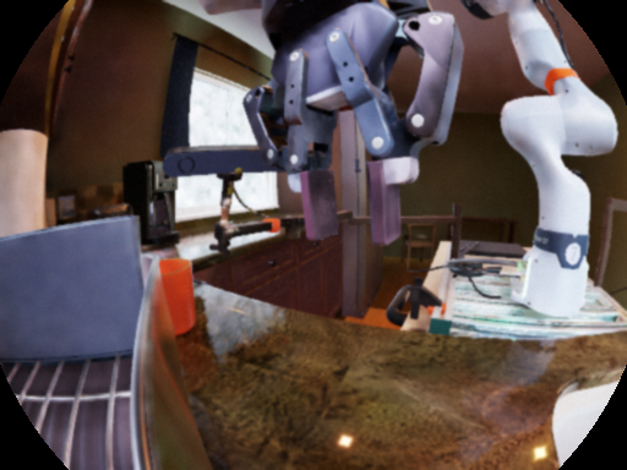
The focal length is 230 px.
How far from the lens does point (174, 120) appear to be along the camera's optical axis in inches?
40.90

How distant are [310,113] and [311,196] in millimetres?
44

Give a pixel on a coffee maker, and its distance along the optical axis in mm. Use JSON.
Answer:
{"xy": [164, 209], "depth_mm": 860}

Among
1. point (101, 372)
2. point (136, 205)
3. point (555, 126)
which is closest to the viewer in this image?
point (101, 372)

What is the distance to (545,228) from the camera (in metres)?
0.26

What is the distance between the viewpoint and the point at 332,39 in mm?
82

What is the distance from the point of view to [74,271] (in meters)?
0.10

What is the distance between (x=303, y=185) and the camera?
0.396 ft

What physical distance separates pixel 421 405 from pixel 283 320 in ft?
0.66

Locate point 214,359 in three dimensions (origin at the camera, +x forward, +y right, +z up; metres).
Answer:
(0.205, -0.103, -0.130)

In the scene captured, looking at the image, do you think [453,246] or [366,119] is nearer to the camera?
[366,119]

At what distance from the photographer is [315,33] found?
9.3cm

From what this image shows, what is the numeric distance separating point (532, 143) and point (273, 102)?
0.42m

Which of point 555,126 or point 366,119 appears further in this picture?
point 555,126

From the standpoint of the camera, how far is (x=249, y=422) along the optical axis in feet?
0.43

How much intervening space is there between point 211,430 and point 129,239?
148 mm

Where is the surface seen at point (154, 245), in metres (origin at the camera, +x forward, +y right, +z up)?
(0.796, -0.642, -0.042)

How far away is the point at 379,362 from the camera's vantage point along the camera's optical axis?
0.656ft
